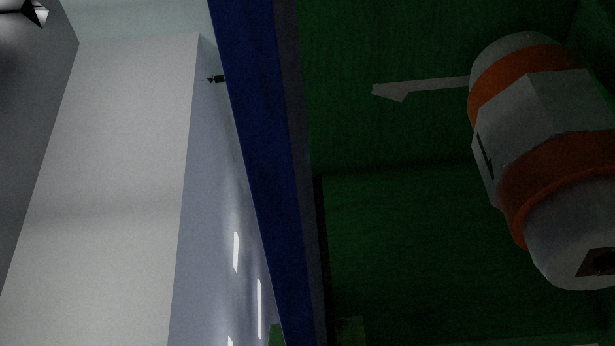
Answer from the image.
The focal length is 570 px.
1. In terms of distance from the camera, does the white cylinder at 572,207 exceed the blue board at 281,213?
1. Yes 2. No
1
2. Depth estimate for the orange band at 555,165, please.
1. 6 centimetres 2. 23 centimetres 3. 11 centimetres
2
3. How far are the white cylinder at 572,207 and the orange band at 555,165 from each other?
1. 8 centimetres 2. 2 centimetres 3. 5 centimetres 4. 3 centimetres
2
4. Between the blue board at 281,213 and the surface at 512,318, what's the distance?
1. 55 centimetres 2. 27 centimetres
2
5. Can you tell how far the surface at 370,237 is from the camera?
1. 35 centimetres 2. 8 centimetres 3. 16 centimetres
1
